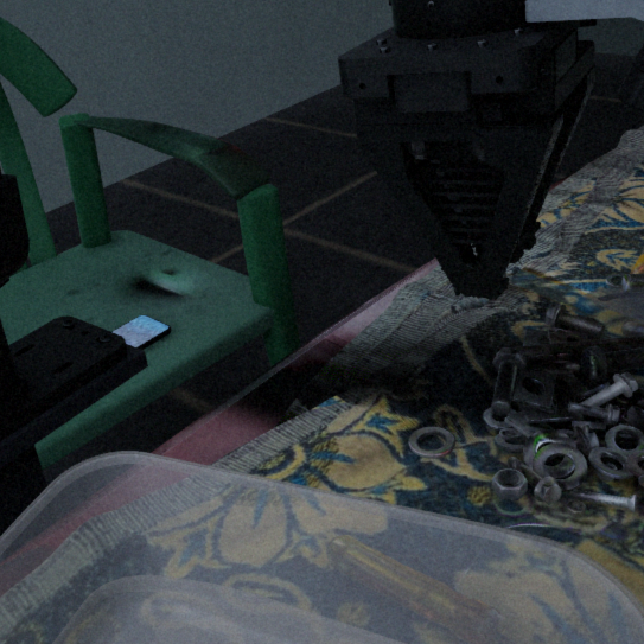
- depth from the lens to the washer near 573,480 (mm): 436
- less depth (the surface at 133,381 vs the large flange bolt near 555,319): large flange bolt near 555,319
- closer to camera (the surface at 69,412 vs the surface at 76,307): surface at 69,412
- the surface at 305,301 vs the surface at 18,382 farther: surface at 305,301
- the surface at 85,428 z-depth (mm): 1111
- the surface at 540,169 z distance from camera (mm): 290
